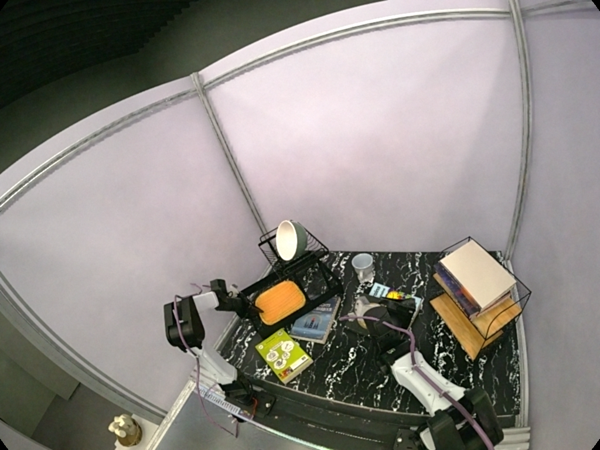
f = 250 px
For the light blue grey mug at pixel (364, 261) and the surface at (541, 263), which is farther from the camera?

light blue grey mug at pixel (364, 261)

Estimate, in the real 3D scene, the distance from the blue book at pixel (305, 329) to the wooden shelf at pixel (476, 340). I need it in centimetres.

62

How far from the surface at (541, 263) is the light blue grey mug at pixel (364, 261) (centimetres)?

72

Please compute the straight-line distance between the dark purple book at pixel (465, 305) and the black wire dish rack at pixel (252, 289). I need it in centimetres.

90

